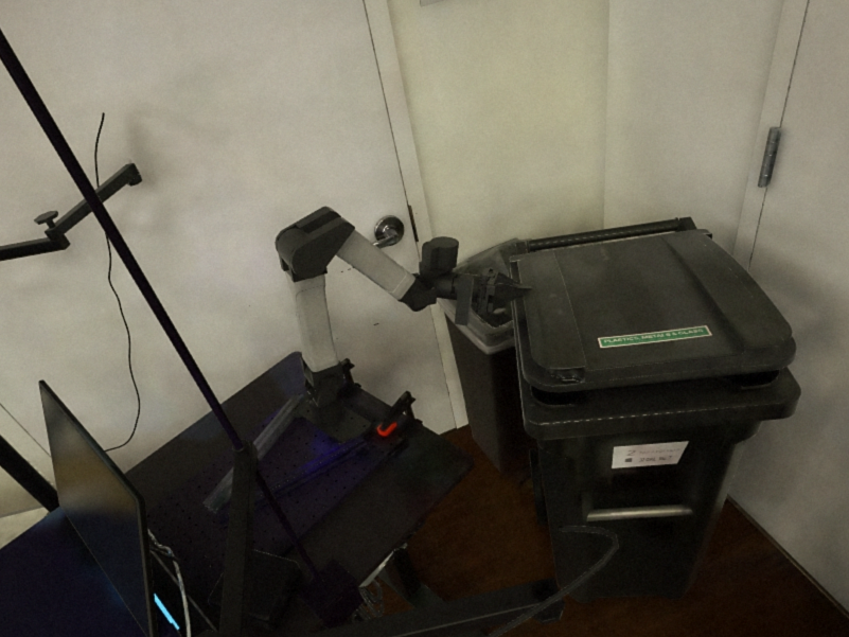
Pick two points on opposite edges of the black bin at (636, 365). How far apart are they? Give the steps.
Actual size ≈ 97.7 cm
Edges: (642, 223), (683, 595)
Size in pixels = sqrt((683 - 642)^2 + (595 - 223)^2) = 374 px
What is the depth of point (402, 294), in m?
1.084
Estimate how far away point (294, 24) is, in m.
1.245
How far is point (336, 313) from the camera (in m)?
1.705
